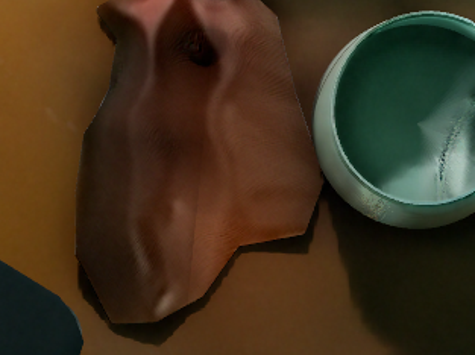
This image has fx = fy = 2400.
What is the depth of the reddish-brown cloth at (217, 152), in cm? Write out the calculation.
Actual size ≈ 6.9 cm
Endpoints: (80, 152), (315, 152)
Size in the image = 315 − 80 = 235 px
Distance = focal length × actual size ÷ size in the image = 2400 × 6.9 ÷ 235 = 70.5 cm
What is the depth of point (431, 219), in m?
0.689
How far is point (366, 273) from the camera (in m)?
0.705
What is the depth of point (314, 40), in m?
0.714
